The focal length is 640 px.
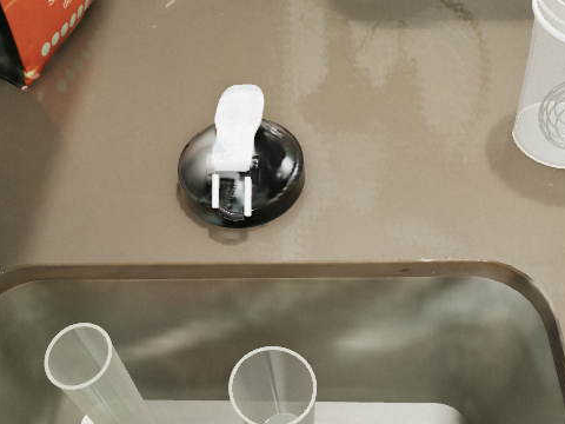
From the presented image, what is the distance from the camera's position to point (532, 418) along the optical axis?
17.70 inches

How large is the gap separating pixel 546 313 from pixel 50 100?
43.7 cm

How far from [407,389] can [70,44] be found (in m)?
0.458

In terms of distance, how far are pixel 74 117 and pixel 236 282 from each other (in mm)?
214

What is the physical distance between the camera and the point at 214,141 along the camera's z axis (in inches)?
18.25

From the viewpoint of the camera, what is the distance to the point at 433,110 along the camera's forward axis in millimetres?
525

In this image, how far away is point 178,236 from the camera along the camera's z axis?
46.5cm

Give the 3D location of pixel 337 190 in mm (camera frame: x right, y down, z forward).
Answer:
(41, -16, 481)

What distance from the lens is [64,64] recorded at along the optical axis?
1.951 feet

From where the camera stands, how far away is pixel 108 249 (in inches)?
18.18

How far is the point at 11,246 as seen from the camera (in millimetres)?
469

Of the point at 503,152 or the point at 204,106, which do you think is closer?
the point at 503,152

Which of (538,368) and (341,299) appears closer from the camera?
(538,368)

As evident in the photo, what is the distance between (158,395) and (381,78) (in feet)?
1.192

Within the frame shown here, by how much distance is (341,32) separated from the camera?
1.951 feet

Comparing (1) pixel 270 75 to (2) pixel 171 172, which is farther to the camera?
(1) pixel 270 75

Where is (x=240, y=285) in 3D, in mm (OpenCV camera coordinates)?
(-31, 54, 471)
